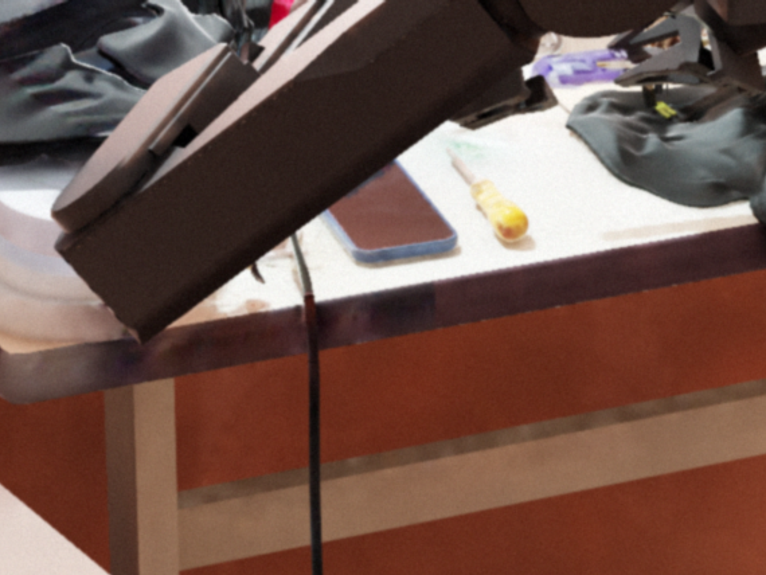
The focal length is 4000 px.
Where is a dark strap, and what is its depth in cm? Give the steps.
Position in the image: (313, 492)
Edge pixels: (300, 247), (322, 568)
Size in pixels = √((322 − 300)² + (568 − 247)²) = 322 px
Real size ≈ 24.0 cm
Distance = focal length × real size / size in pixels = 4000 × 24.0 / 322 = 298.1 cm
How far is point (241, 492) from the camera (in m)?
3.300
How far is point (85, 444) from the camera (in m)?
3.493
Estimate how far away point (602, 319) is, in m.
3.644
